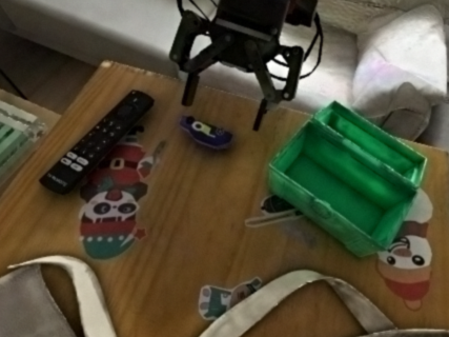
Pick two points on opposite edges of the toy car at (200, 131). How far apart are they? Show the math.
Real span ≈ 6.8 cm
Edges: (178, 123), (233, 143)
Span in pixels = √((233 - 178)² + (143 - 123)²) = 59 px
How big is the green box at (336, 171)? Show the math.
Real span ≈ 14.3 cm
Edges: (288, 141), (405, 215)
Span in pixels = √((405 - 288)² + (215 - 141)²) = 138 px
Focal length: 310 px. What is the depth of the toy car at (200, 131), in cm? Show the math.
Distance = focal length × real span / span in pixels = 310 × 6.8 / 59 = 35.7 cm
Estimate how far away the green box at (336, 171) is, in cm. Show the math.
Distance = focal length × real span / span in pixels = 310 × 14.3 / 138 = 32.1 cm
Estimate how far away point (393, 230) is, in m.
0.301
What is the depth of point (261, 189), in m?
0.366
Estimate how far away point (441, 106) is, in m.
1.198
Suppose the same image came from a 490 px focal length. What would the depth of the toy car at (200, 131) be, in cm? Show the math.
Distance = focal length × real span / span in pixels = 490 × 6.8 / 59 = 56.5 cm
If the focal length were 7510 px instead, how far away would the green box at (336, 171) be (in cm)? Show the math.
Distance = focal length × real span / span in pixels = 7510 × 14.3 / 138 = 778.2 cm
